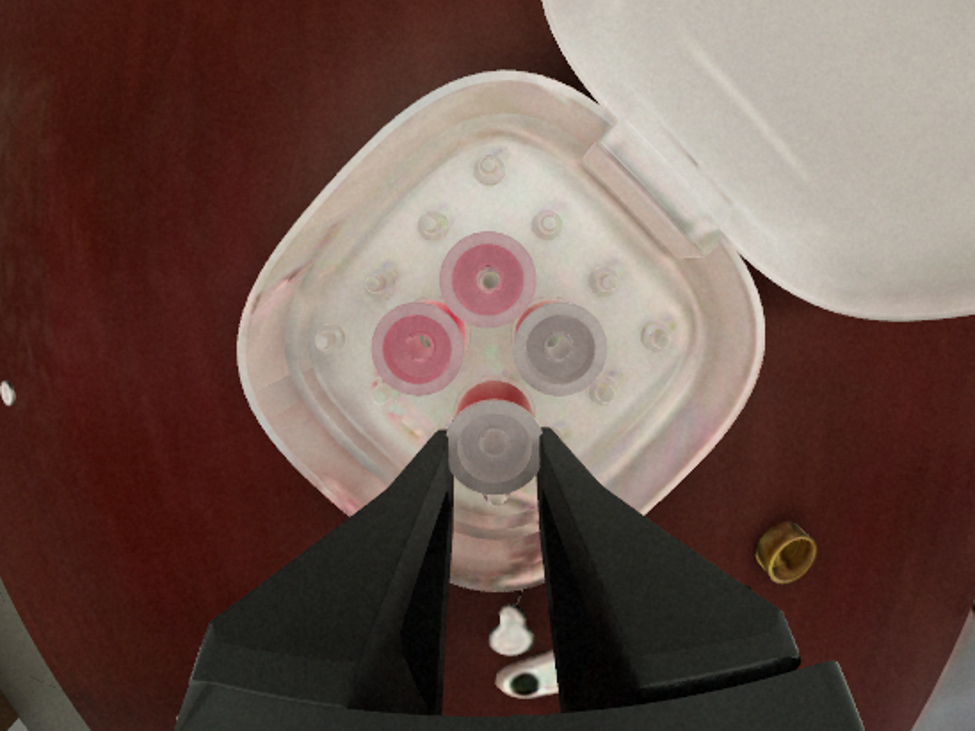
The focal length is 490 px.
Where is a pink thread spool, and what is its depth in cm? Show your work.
Position in the image: (516, 264)
Endpoints: (439, 279), (535, 279)
Apparent span = 535 - 439 = 96 px
Actual span ~ 2.2 cm
Distance = focal length * actual span / apparent span = 490 * 2.2 / 96 = 11.2 cm
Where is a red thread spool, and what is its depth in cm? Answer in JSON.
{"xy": [493, 436], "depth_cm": 12.5}
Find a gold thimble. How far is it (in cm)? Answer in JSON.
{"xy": [794, 562], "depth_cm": 15.9}
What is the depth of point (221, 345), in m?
0.14
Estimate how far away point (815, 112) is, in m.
0.08
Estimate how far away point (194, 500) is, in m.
0.15
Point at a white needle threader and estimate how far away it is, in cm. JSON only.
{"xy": [504, 637], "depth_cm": 16.2}
